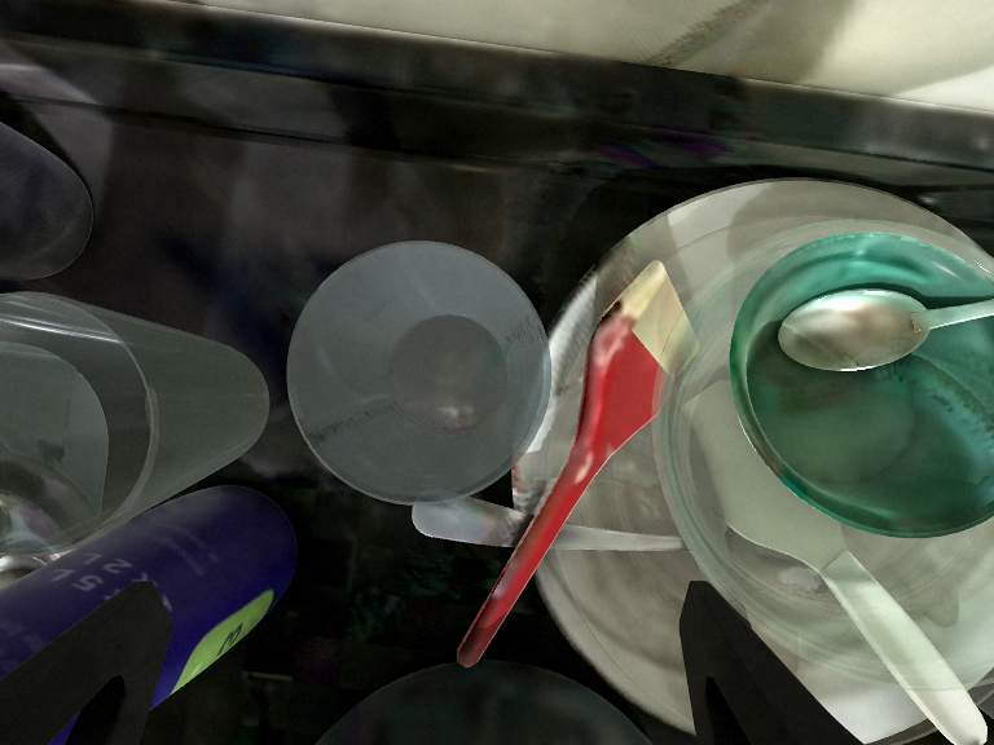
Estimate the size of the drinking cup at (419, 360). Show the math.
Actual span ≈ 8.5 cm
Edges: (419, 240), (419, 505)
Span in pixels = 505 - 240 = 265 px
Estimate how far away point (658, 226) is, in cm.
27.9
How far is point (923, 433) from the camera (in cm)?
26.9
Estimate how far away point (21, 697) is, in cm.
8.1
